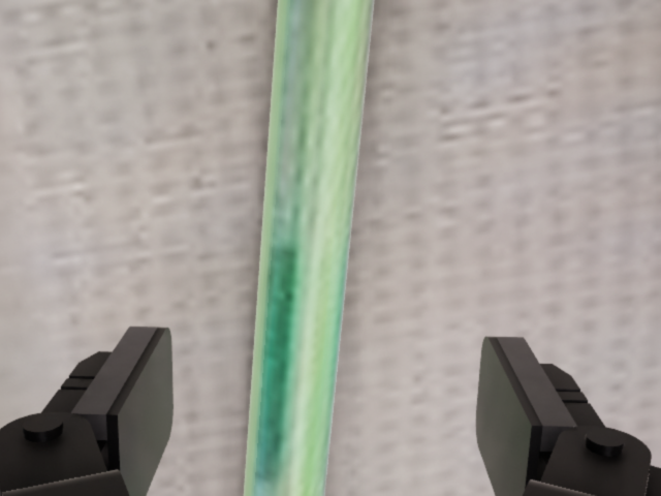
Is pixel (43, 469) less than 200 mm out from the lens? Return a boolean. True
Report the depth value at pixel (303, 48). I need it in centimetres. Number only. 22.6
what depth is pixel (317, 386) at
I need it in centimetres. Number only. 25.6
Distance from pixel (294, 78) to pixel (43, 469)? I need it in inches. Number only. 5.9
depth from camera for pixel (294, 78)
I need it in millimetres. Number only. 229
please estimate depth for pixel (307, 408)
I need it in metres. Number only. 0.256
